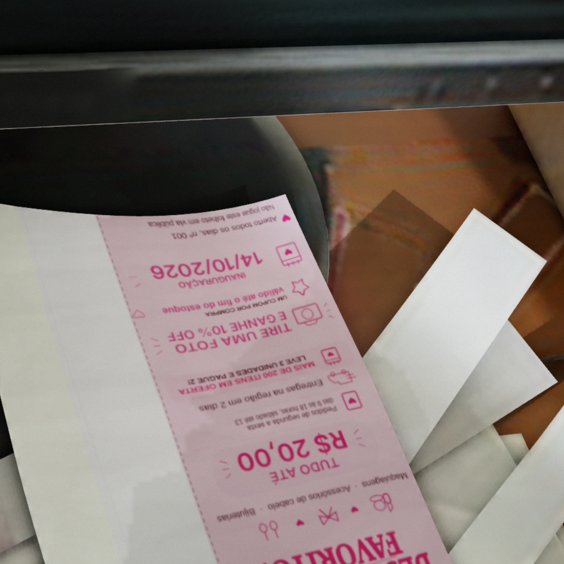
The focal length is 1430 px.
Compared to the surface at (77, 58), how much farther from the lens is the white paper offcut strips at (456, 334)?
8.1 cm
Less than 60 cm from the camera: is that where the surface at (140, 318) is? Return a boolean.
true
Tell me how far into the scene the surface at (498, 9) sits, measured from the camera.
32.6 cm
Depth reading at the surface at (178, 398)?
33.5 cm
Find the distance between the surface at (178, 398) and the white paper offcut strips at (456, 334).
8.4 cm
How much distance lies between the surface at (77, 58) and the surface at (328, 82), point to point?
5.9 cm
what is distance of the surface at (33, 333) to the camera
33.4 cm
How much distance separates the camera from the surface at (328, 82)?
32.4 cm
